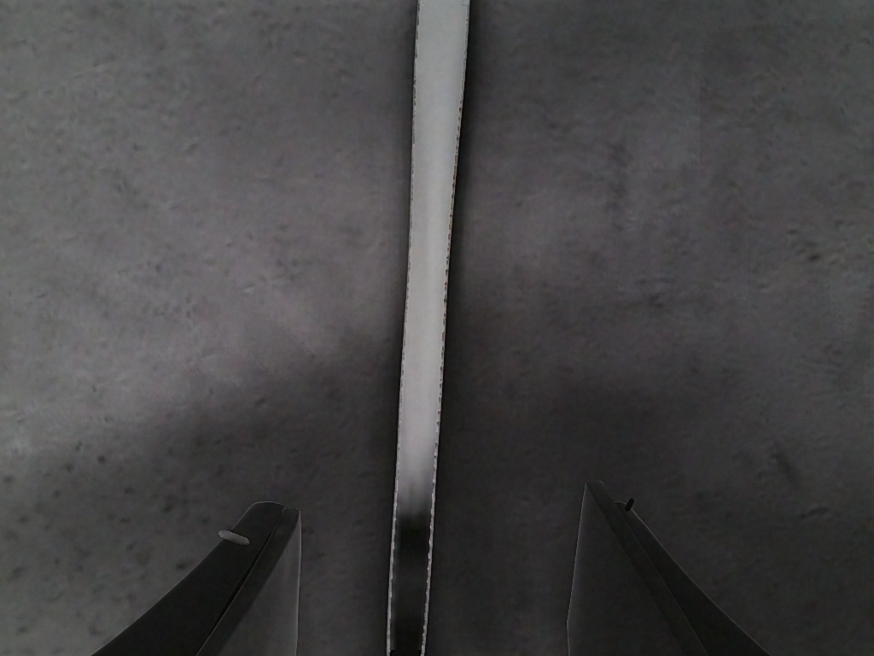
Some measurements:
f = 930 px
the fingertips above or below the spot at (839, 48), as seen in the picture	below
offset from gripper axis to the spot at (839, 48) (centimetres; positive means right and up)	[7.3, 5.7]
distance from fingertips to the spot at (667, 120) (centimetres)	9.1
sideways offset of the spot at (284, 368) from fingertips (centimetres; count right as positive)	-2.6
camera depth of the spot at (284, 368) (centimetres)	15.9
